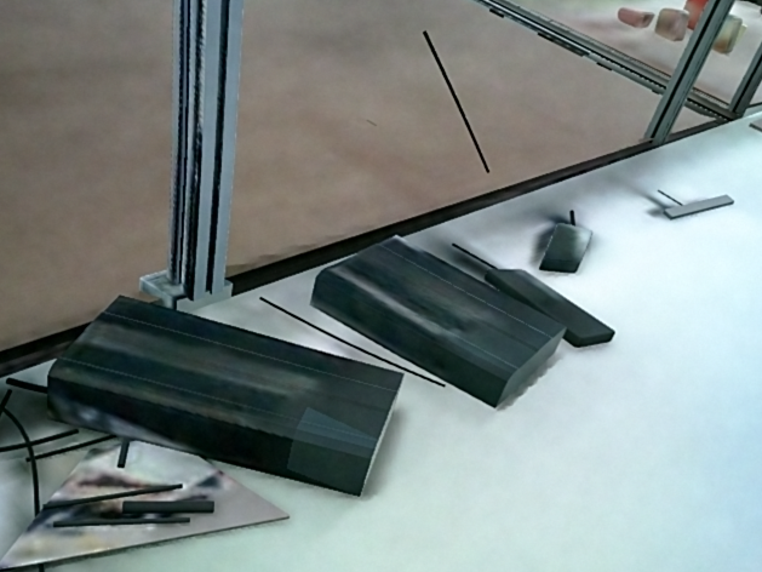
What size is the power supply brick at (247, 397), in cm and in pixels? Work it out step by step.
True span ≈ 26.2 cm
Edges: (64, 352), (385, 431)
Apparent span = √((385 - 64)² + (431 - 352)²) = 331 px
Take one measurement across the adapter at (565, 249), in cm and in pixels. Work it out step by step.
True span ≈ 5.1 cm
Edges: (548, 243), (582, 256)
Apparent span = √((582 - 548)² + (256 - 243)²) = 36 px
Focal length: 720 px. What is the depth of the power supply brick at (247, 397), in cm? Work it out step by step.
Depth = focal length · true span / apparent span = 720 · 26.2 / 331 = 57.0 cm
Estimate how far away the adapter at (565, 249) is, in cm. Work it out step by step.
Depth = focal length · true span / apparent span = 720 · 5.1 / 36 = 102.0 cm
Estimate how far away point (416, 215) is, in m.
1.00
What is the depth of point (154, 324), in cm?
62.7
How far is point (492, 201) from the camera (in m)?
1.13
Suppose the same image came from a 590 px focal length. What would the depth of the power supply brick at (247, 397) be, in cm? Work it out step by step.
Depth = focal length · true span / apparent span = 590 · 26.2 / 331 = 46.7 cm
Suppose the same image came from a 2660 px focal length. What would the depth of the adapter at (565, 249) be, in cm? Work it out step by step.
Depth = focal length · true span / apparent span = 2660 · 5.1 / 36 = 376.8 cm
